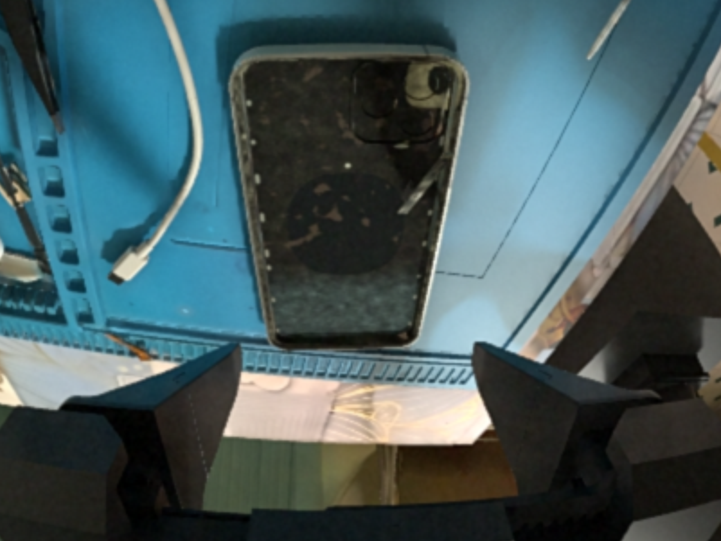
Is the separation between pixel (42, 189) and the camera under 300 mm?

Yep

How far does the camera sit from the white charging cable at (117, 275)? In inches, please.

7.6

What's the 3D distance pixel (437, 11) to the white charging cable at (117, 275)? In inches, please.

6.2

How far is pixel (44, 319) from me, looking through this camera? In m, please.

0.219

